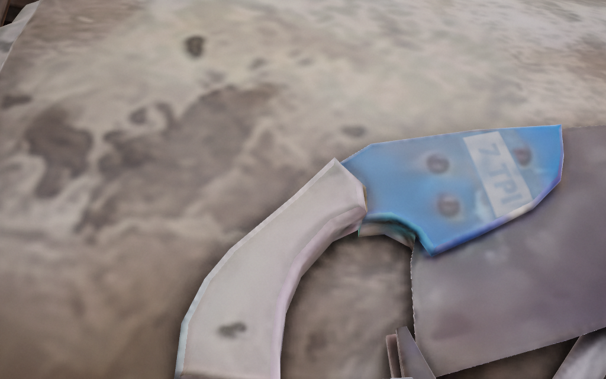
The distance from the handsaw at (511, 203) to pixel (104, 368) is 163 millimeters.
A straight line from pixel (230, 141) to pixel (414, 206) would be 84 millimeters long.
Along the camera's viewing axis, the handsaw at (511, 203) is 253 millimeters out.
